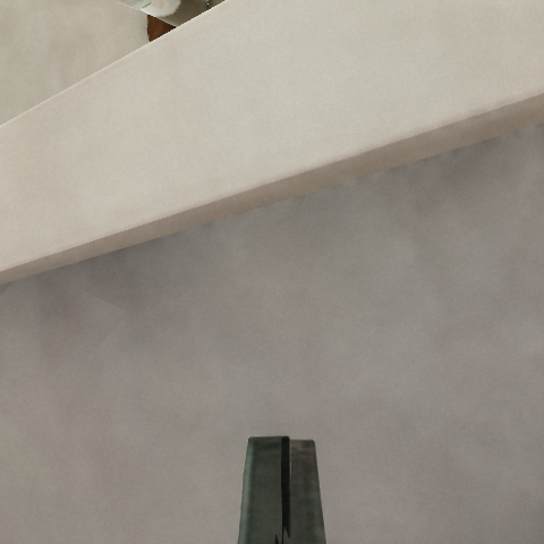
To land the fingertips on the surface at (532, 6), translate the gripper 5.4 centimeters to the right, 7.8 centimeters up and 5.8 centimeters forward.
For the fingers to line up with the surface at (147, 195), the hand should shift 4.3 centimeters to the left.
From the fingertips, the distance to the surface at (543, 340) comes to 8.5 centimeters.
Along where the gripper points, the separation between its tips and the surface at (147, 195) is 10.4 centimeters.
